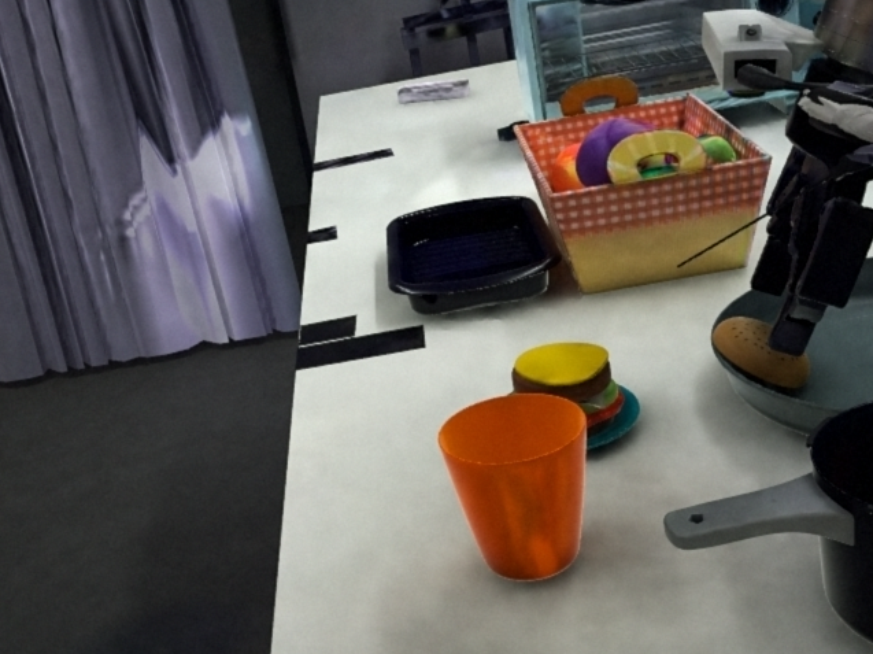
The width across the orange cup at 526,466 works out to 7 cm.
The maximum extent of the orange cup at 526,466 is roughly 10 cm.
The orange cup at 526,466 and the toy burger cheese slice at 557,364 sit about 18 cm from each other.
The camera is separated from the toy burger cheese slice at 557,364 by 76 cm.
